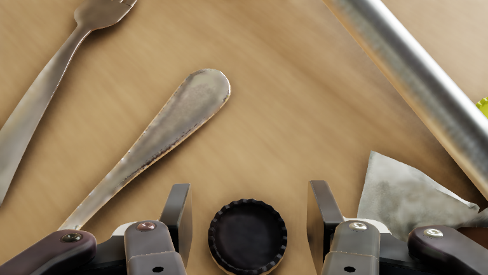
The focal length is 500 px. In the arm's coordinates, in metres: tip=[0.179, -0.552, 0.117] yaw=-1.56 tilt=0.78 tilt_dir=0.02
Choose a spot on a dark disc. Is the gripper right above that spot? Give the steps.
Dark disc: pixel (243, 237)
Where the gripper would land: (249, 229)
Gap right in the image ≈ -0.002 m
Gap up in the image ≈ -0.003 m
Image right, in the arm's axes = (cos(yaw), sin(yaw)) = (cos(-1.56), sin(-1.56)) = (0.011, -1.000)
Image up, in the arm's axes = (-sin(yaw), cos(yaw)) = (1.000, 0.011)
Move = gap right * image right + gap up * image up = -0.002 * (0.011, -1.000) + (-0.003) * (1.000, 0.011) = (-0.003, 0.002) m
Goal = tip + move = (0.179, -0.552) + (-0.003, 0.002) = (0.176, -0.550) m
Length of the move = sqrt((-0.003)^2 + 0.002^2) = 0.004 m
Lined up (within 0.02 m)? 0.004 < 0.02, so yes
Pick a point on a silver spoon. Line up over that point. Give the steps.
Silver spoon: pixel (196, 104)
Where the gripper would land: (249, 229)
Gap right in the image ≈ -0.024 m
Gap up in the image ≈ 0.062 m
Image right, in the arm's axes = (cos(yaw), sin(yaw)) = (cos(-1.56), sin(-1.56)) = (0.011, -1.000)
Image up, in the arm's axes = (-sin(yaw), cos(yaw)) = (1.000, 0.011)
Move = gap right * image right + gap up * image up = -0.024 * (0.011, -1.000) + 0.062 * (1.000, 0.011) = (0.062, 0.025) m
Goal = tip + move = (0.179, -0.552) + (0.062, 0.025) = (0.241, -0.527) m
Length of the move = sqrt(0.062^2 + 0.025^2) = 0.067 m
Lined up already (within 0.02 m)? 0.067 >= 0.02, so no
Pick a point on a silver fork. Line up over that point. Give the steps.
Silver fork: pixel (35, 100)
Where the gripper would land: (249, 229)
Gap right in the image ≈ -0.098 m
Gap up in the image ≈ 0.061 m
Image right, in the arm's axes = (cos(yaw), sin(yaw)) = (cos(-1.56), sin(-1.56)) = (0.011, -1.000)
Image up, in the arm's axes = (-sin(yaw), cos(yaw)) = (1.000, 0.011)
Move = gap right * image right + gap up * image up = -0.098 * (0.011, -1.000) + 0.061 * (1.000, 0.011) = (0.060, 0.099) m
Goal = tip + move = (0.179, -0.552) + (0.060, 0.099) = (0.239, -0.453) m
Length of the move = sqrt(0.060^2 + 0.099^2) = 0.116 m
Lined up already (within 0.02 m)? 0.116 >= 0.02, so no
